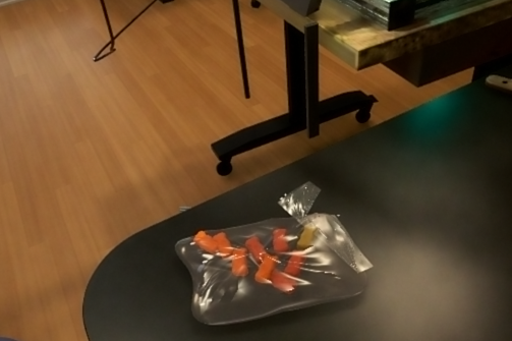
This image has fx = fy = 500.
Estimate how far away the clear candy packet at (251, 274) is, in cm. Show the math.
Physical span ≈ 14.2 cm
Edge pixels: (191, 303), (346, 231)
Span in the image = √((346 - 191)² + (303 - 231)²) = 171 px
Distance = focal length × physical span / span in the image = 500 × 14.2 / 171 = 41.5 cm
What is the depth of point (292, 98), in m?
1.462
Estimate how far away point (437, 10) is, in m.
0.627
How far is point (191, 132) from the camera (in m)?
1.775
